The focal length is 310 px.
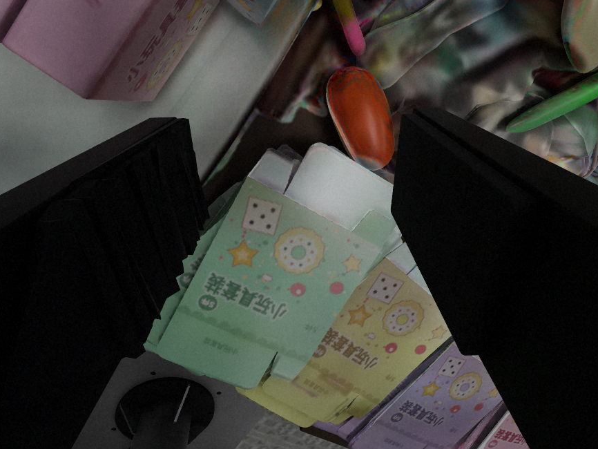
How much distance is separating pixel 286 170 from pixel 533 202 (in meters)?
0.131

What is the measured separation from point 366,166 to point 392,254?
0.055 m

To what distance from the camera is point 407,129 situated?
6.9 cm

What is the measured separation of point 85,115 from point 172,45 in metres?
0.077

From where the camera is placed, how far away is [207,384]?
871mm

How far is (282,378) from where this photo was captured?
196 millimetres

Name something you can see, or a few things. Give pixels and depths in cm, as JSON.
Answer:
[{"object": "flat lilac cardboard box", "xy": [449, 378], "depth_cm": 23.7}, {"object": "long green toy", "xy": [558, 105], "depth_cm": 15.1}, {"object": "pink box", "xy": [105, 21], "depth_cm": 8.2}, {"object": "mint green box", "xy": [255, 314], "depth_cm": 18.2}, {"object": "orange trinket", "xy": [373, 130], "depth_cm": 15.8}]

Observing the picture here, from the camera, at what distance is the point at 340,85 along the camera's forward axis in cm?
15.5

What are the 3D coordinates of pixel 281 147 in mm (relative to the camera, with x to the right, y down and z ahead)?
(-9, -41, 164)

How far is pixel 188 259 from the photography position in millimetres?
172

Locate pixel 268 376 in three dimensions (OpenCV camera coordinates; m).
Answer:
(-0.019, 0.097, 0.207)

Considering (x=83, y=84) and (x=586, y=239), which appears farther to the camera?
(x=83, y=84)

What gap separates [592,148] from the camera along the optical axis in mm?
157

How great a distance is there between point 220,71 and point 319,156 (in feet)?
0.237

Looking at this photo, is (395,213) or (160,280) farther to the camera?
(395,213)

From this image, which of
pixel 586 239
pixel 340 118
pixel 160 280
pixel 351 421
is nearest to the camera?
pixel 586 239

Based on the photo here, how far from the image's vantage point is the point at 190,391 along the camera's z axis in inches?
33.72

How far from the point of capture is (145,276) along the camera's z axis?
0.055m
